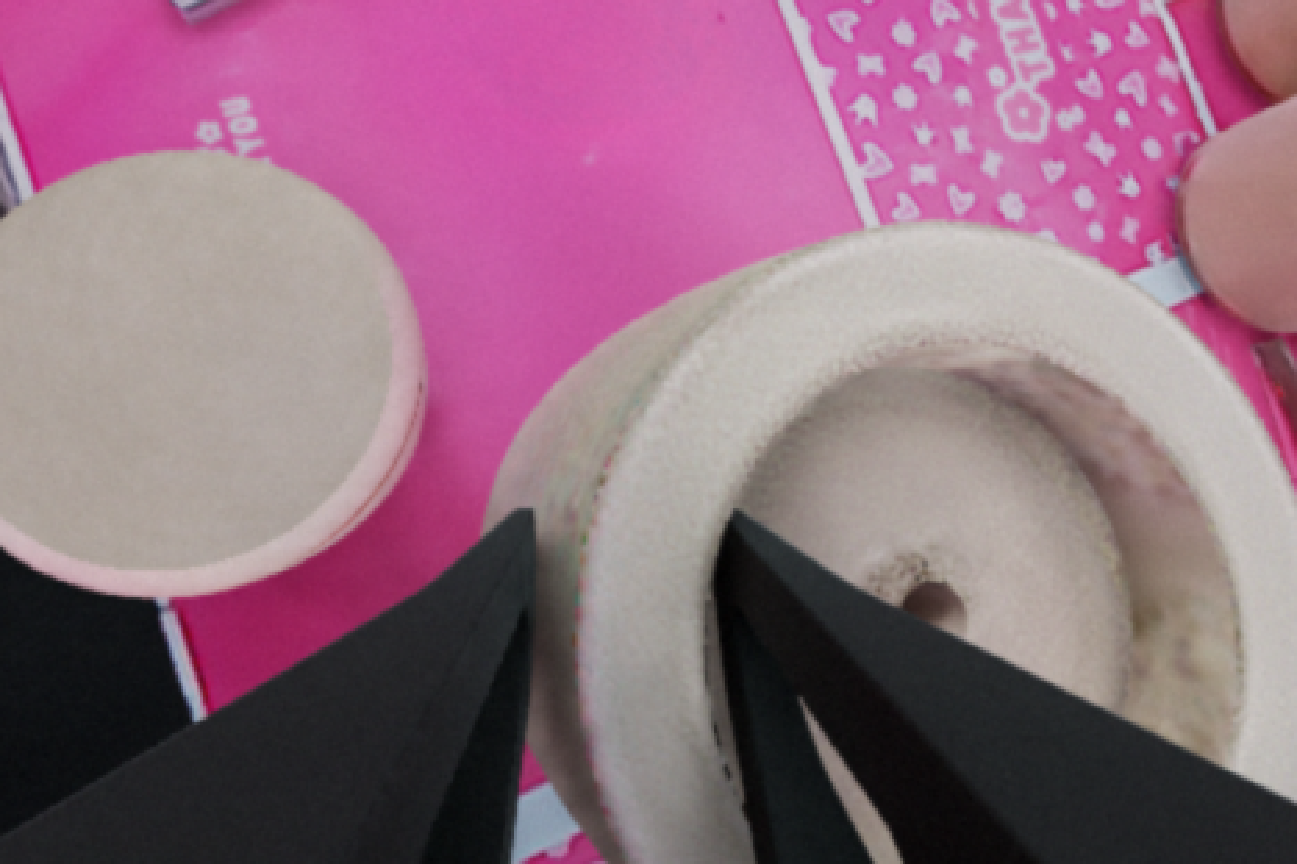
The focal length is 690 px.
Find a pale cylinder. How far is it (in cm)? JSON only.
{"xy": [137, 359], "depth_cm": 20.5}
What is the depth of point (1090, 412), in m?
0.115
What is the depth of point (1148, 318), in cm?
11.1
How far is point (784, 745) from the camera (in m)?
0.084
